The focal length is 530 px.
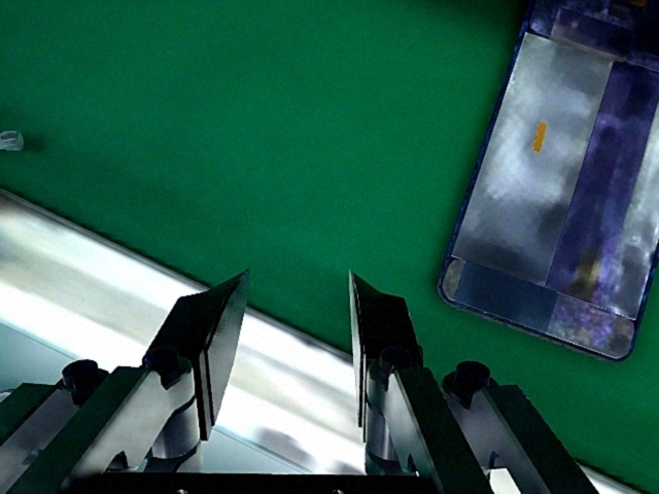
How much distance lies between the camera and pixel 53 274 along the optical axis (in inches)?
7.69

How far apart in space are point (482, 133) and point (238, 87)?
100 millimetres

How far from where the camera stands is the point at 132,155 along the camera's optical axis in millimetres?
211

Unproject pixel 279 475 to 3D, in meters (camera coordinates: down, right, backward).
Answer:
(0.031, -0.007, -0.071)

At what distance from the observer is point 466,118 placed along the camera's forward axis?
0.21 metres

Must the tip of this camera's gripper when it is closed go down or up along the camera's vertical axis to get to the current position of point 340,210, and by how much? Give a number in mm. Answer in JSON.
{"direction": "up", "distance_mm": 23}

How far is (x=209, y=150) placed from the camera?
211 millimetres

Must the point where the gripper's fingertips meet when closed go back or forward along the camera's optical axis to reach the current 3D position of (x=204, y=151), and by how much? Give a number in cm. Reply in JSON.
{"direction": "forward", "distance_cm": 5.0}

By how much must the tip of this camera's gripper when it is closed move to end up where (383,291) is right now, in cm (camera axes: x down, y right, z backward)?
(0.8, 3.0, -4.2)

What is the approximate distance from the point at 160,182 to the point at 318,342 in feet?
0.29

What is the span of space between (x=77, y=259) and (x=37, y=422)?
13.4 cm

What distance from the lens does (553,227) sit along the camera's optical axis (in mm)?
201

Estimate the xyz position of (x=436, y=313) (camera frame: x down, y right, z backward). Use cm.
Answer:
(2.5, 4.0, -20.1)

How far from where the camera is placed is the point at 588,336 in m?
0.19

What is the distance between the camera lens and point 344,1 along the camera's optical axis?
21.9 centimetres

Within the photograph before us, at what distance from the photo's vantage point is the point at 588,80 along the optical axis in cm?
20.9

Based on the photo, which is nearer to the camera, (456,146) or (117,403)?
(117,403)

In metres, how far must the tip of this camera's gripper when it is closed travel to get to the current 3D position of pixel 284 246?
0.05

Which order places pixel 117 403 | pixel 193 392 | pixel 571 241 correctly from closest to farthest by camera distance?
pixel 117 403 < pixel 193 392 < pixel 571 241

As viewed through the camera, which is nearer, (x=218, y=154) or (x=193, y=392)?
(x=193, y=392)

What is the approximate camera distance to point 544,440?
68mm

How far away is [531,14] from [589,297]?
0.374 ft

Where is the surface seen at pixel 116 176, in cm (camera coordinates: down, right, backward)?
(-2.8, -8.4, -20.9)

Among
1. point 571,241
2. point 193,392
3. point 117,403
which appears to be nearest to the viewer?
point 117,403

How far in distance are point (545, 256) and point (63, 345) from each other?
18.1cm

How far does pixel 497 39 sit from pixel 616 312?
0.12m
